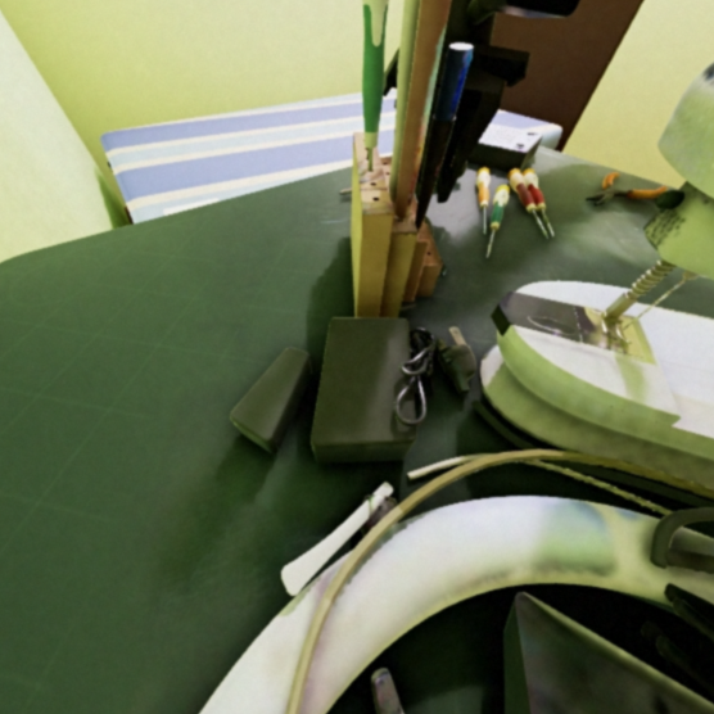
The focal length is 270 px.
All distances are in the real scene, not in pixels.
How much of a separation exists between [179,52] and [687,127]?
215.4 centimetres

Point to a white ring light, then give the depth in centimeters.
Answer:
(552, 546), 10.6 centimeters

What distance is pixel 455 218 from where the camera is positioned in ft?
0.980

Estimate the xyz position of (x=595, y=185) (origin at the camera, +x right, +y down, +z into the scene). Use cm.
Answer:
(30.7, -22.5, 35.9)

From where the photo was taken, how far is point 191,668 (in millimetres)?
104

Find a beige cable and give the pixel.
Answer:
(303,670)

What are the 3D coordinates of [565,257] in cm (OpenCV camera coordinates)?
(19.5, -9.6, 26.4)

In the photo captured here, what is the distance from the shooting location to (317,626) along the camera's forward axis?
9.0 centimetres

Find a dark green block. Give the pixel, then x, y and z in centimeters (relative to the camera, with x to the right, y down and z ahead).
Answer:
(288, 375), at (-3.9, 0.9, 15.0)

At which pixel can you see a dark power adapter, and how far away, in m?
[373, 353], 0.152 m

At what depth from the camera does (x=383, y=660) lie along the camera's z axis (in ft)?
0.359

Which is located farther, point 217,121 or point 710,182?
point 217,121

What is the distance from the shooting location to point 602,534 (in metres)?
0.108

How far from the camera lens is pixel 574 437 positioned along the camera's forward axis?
0.155 metres

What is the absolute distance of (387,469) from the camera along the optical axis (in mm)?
147

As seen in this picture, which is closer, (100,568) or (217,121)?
(100,568)

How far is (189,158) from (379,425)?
135.4 cm

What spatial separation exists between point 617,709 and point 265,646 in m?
0.095

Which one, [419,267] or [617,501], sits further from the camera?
[419,267]

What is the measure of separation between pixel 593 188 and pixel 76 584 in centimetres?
57.6

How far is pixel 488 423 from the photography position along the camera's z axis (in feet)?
0.542
